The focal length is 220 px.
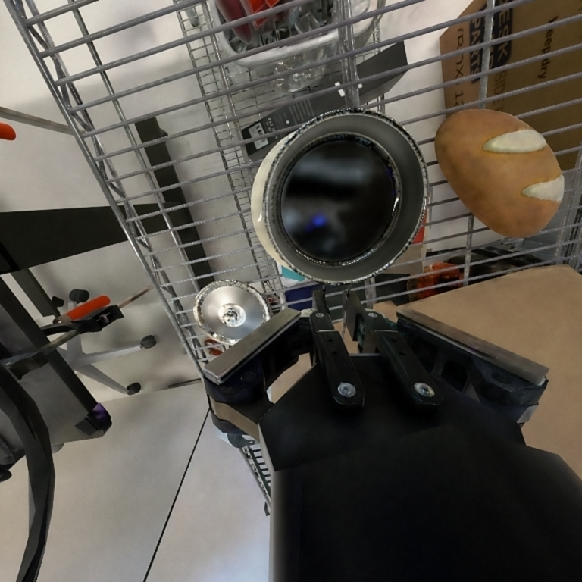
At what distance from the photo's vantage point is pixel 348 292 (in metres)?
0.155

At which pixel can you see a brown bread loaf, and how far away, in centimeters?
(511, 191), 17.7 centimeters

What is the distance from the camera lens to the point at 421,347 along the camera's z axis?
120mm

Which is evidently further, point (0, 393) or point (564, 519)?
point (0, 393)

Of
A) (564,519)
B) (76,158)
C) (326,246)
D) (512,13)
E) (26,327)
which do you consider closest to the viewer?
(564,519)

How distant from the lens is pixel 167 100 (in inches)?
29.96

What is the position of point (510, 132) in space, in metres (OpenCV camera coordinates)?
(0.168, -0.121, 0.167)

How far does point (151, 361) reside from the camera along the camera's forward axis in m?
1.209

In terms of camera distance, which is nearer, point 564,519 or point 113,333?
point 564,519

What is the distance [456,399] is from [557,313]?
0.866ft

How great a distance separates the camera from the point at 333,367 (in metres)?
0.083

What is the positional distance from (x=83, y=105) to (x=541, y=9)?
2.928ft

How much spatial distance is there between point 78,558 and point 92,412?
84.0 cm

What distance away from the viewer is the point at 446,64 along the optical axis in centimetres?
71.3

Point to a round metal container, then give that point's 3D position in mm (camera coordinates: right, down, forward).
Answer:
(320, 200), at (21, -64, 153)

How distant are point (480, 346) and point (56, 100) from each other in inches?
14.39

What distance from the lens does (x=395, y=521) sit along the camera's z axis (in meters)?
0.034

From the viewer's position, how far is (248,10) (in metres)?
0.476

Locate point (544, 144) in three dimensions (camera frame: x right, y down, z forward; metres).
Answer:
(0.197, -0.114, 0.169)
